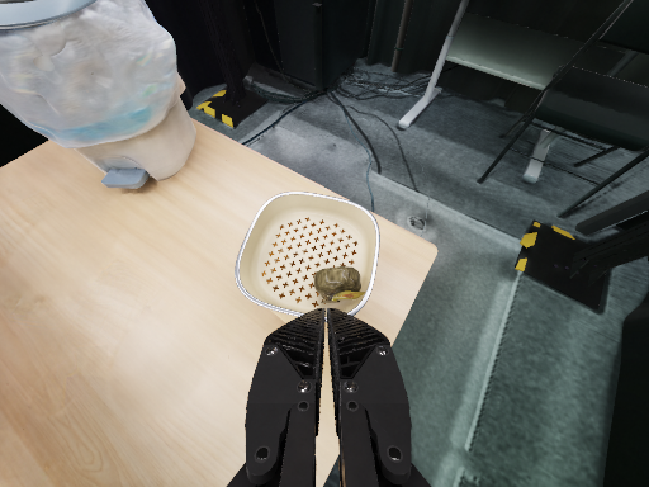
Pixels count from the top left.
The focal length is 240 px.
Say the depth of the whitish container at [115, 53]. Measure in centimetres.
30 centimetres
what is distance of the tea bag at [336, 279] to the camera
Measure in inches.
9 inches
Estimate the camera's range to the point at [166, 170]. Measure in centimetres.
45 centimetres
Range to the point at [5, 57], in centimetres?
25 centimetres
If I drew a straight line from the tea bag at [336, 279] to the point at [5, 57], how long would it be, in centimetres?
42 centimetres
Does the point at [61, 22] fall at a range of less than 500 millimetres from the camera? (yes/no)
Yes
